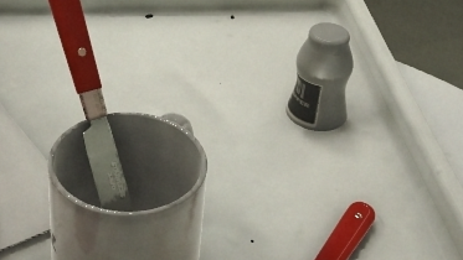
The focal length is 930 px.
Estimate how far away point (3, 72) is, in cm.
69.3
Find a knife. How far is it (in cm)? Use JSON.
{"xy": [77, 58], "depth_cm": 49.1}
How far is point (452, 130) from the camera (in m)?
0.676
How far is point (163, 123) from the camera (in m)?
0.501
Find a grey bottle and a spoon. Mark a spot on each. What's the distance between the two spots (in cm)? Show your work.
Grey bottle: pixel (305, 103), depth ≈ 65.2 cm
Spoon: pixel (356, 230), depth ≈ 56.2 cm
Difference across the image ≈ 7.6 cm
Depth difference = 65.2 - 56.2 = 9.0 cm
Distance = sqrt(difference across the image^2 + depth difference^2) = sqrt(7.6^2 + 9.0^2) = 11.8 cm
